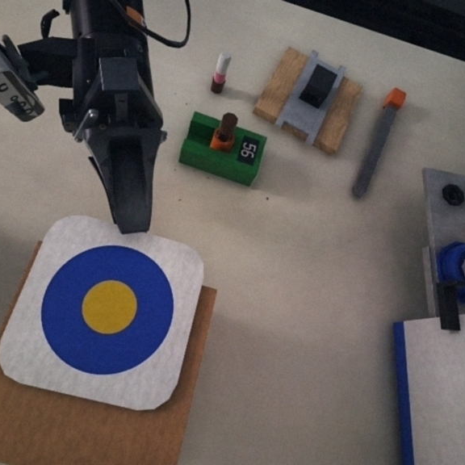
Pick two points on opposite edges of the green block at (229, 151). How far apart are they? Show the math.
True span ~ 9.7 cm
Opposite edges: (186, 136), (260, 162)
Span in pixels = sqrt((260 - 186)**2 + (162 - 136)**2) = 78 px
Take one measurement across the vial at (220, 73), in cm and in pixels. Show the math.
True span ~ 5.7 cm
Opposite edges: (215, 93), (226, 51)
Span in pixels = sqrt((226 - 215)**2 + (93 - 51)**2) = 43 px
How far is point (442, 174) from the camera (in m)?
0.420
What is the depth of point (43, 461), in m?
0.224
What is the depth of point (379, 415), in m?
0.377
